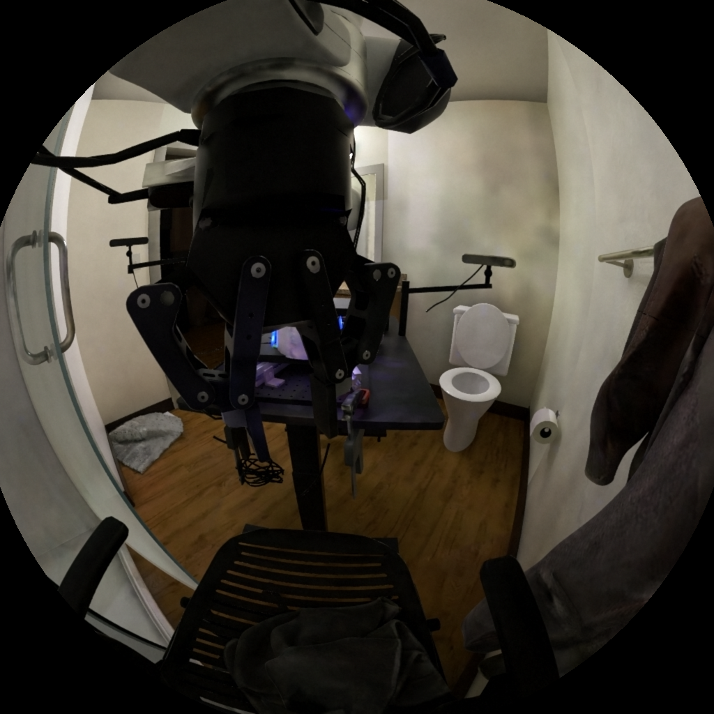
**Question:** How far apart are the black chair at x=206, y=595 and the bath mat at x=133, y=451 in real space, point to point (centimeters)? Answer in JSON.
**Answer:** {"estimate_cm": 146.0}

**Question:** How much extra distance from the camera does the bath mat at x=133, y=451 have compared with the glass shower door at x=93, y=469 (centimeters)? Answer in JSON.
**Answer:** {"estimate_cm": 85.0}

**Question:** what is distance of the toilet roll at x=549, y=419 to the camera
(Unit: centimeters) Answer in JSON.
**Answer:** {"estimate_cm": 77.3}

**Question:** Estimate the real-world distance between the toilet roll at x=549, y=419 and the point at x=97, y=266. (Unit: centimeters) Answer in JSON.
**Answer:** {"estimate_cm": 251.7}

